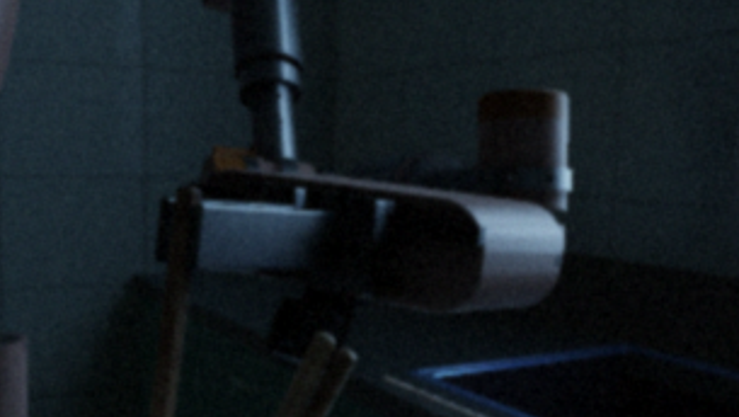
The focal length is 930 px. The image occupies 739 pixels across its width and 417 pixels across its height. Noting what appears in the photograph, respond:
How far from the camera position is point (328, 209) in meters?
0.37

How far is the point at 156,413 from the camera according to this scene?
31.5cm

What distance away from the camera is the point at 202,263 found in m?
0.31

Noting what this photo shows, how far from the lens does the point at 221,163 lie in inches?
31.82

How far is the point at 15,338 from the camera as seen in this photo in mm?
572

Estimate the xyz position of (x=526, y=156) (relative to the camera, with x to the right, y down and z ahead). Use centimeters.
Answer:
(9.1, -2.9, 54.8)

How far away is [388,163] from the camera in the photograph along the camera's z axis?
0.69 metres

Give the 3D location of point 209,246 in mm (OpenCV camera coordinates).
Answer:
(-54, 13, 314)

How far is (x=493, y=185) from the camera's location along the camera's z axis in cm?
55.2

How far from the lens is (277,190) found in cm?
38.4

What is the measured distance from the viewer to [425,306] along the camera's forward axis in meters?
0.36

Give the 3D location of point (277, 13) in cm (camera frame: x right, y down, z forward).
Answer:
(-8.9, -18.5, 90.6)
